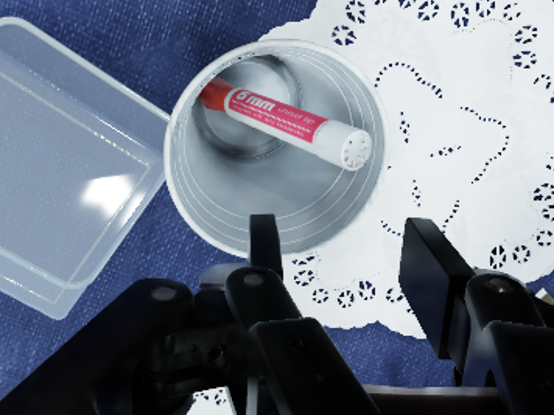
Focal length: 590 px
Query: In order to align with the marker at (347, 146), should the arm translate left or right? Use a full sentence.
Result: In this image, the marker at (347, 146) sits on the gripper's right.
Query: Say how far the tool tip is from the clear plastic container at (11, 120). A rough figure will do. Use a full sentence.
Result: The distance separating the clear plastic container at (11, 120) from the fingertips is 8 inches.
Query: Camera distance of the white doily at (483, 205)? A rough figure will do. Use a full sentence.
Result: Along the camera's viewing axis, the white doily at (483, 205) is 15 inches out.
Query: How deep is the marker at (347, 146) relative to the fingertips, in the gripper's pointing direction? A rough figure will do. Use a full sentence.
Result: The remaining forward travel before the fingers are even with the marker at (347, 146) is 4 inches.
Query: From the wrist camera view, how far is pixel (101, 56) from the fingertips? A rough figure will do. Use a full sentence.
Result: The distance from the fingertips to pixel (101, 56) is 9 inches.
Query: How far does pixel (520, 48) sit from the gripper fingertips? A rough figure will do. Use a full sentence.
Result: The straight-line distance between the gripper tips and pixel (520, 48) is 10 inches.
Query: Where does the white doily at (483, 205) sit, left or right, with respect to the gripper? Use a full sentence.
Result: Relative to my fingers, the white doily at (483, 205) is on my right.
